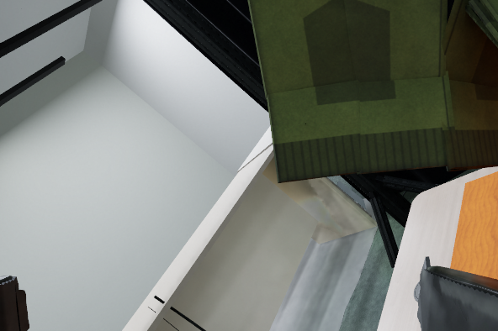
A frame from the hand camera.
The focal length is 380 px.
Operator: Must the jaws be moved left so they line up with the spot at pixel (463,23)?
1) Yes
2) No
Robot: 2) No
Operator: How far off is the spot at pixel (355,22) from the hand's fingertips?
1) 0.27 metres
2) 0.42 metres
Robot: 1) 0.27 metres
Operator: Measure how far the spot at pixel (463,23) sits above or below the gripper's centerline in the wrist view.
1) down: 0.09 metres
2) up: 0.09 metres
Robot: 2) up: 0.09 metres
